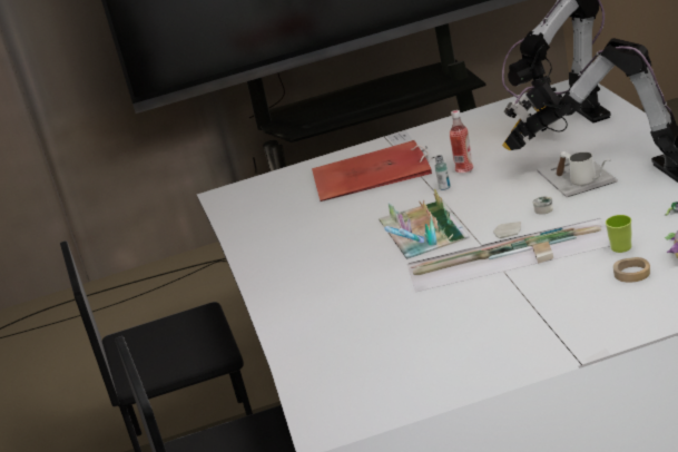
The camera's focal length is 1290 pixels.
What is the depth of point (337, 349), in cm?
359.3
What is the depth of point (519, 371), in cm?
328.5
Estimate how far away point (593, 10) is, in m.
4.382
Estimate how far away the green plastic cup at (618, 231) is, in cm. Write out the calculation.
Actual size ≈ 10.8 cm
Edge pixels: (618, 214), (618, 252)
Apparent size = 252 - 214 = 38 px
Distance from the camera = focal length × actual size / apparent size = 1290 × 10.8 / 38 = 366.6 cm
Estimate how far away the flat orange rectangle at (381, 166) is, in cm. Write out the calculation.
Actual size ≈ 41.1 cm
Edge pixels: (315, 184), (428, 155)
Apparent size = √((428 - 315)² + (184 - 155)²) = 117 px
Distance from the camera = focal length × actual size / apparent size = 1290 × 41.1 / 117 = 453.2 cm
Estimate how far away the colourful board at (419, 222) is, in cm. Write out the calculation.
Actual size ≈ 21.1 cm
Edge pixels: (388, 233), (451, 212)
Apparent size = √((451 - 388)² + (233 - 212)²) = 66 px
Distance from the camera = focal length × actual size / apparent size = 1290 × 21.1 / 66 = 412.4 cm
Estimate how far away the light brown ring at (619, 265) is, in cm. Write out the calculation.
Actual size ≈ 9.7 cm
Edge pixels: (613, 269), (650, 269)
Apparent size = 650 - 613 = 37 px
Distance from the camera = focal length × actual size / apparent size = 1290 × 9.7 / 37 = 338.2 cm
